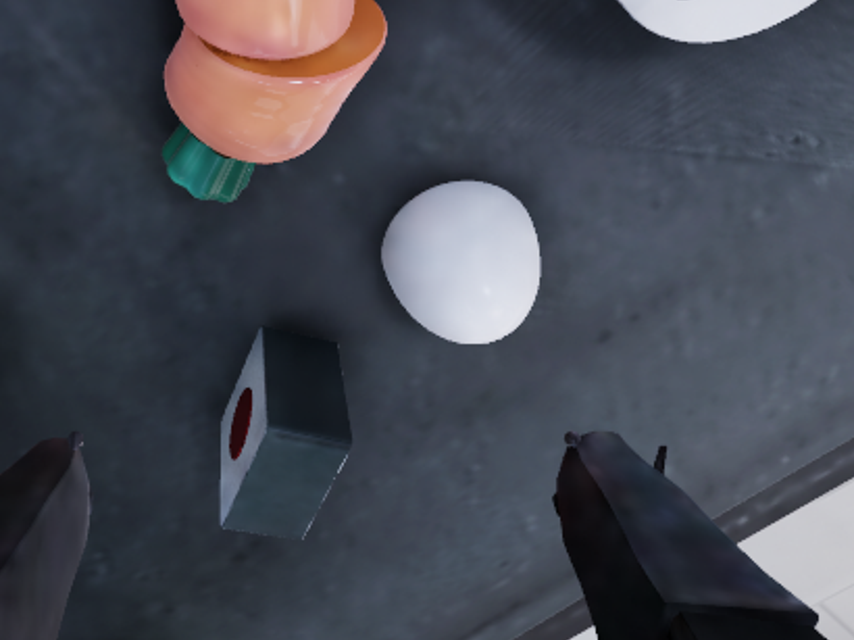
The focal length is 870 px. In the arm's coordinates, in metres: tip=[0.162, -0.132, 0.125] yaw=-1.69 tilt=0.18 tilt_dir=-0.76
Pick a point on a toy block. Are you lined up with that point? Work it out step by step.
Toy block: pixel (309, 417)
Where the gripper would land: (288, 158)
Offset right in the image ≈ 0.002 m
Offset up in the image ≈ -0.067 m
Image right, in the arm's axes = (cos(yaw), sin(yaw)) = (cos(-1.69), sin(-1.69)) = (-0.119, -0.993)
Image up, in the arm's axes = (-sin(yaw), cos(yaw)) = (0.993, -0.119)
Move = offset right * image right + offset up * image up = 0.002 * (-0.119, -0.993) + (-0.067) * (0.993, -0.119) = (-0.067, 0.006) m
Target = tip + move = (0.162, -0.132) + (-0.067, 0.006) = (0.095, -0.126) m
Distance to move = sqrt((-0.067)^2 + 0.006^2) = 0.067 m
Lined up (within 0.02 m)? 0.067 >= 0.02, so no
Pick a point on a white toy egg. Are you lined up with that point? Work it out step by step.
White toy egg: pixel (486, 276)
Where the gripper would land: (288, 158)
Offset right in the image ≈ 0.041 m
Offset up in the image ≈ -0.032 m
Image right, in the arm's axes = (cos(yaw), sin(yaw)) = (cos(-1.69), sin(-1.69)) = (-0.119, -0.993)
Image up, in the arm's axes = (-sin(yaw), cos(yaw)) = (0.993, -0.119)
Move = offset right * image right + offset up * image up = 0.041 * (-0.119, -0.993) + (-0.032) * (0.993, -0.119) = (-0.037, -0.037) m
Target = tip + move = (0.162, -0.132) + (-0.037, -0.037) = (0.125, -0.169) m
Distance to move = sqrt((-0.037)^2 + (-0.037)^2) = 0.052 m
Lined up (within 0.02 m)? 0.052 >= 0.02, so no
